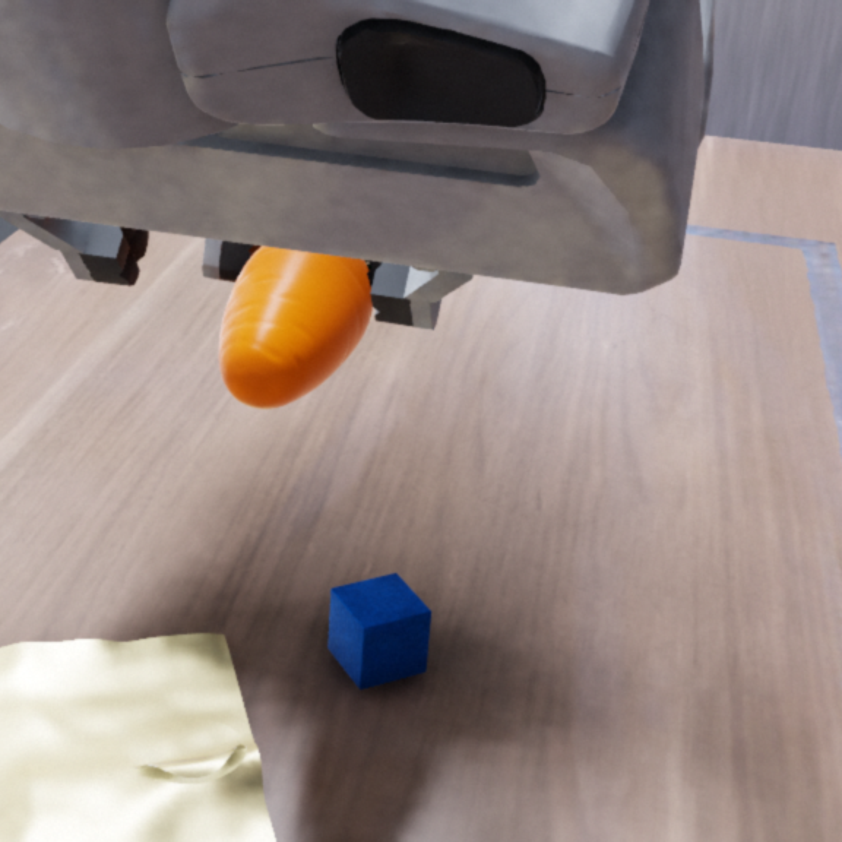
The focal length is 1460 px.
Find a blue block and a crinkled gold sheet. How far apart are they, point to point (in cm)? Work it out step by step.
Blue block: pixel (374, 630), depth ~ 46.6 cm
Crinkled gold sheet: pixel (196, 746), depth ~ 44.0 cm
Difference in the image plane ~ 6.2 cm
Depth difference = 46.6 - 44.0 = 2.6 cm
Total distance = sqrt(difference in the image plane**2 + depth difference**2) = sqrt(6.2**2 + 2.6**2) = 6.7 cm
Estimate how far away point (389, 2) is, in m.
0.21
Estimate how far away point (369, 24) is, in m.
0.21
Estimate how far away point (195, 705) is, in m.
0.46
